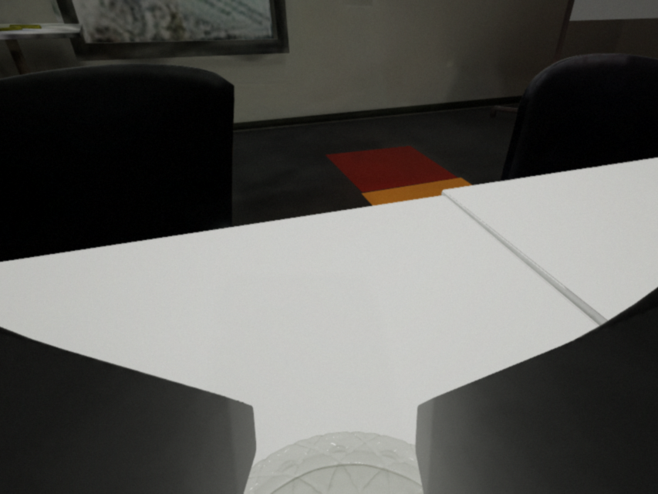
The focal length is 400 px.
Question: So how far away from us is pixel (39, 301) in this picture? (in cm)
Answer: 28.0 centimetres

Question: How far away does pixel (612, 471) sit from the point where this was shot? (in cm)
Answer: 2.3 centimetres

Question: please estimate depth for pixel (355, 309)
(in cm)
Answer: 26.0 centimetres

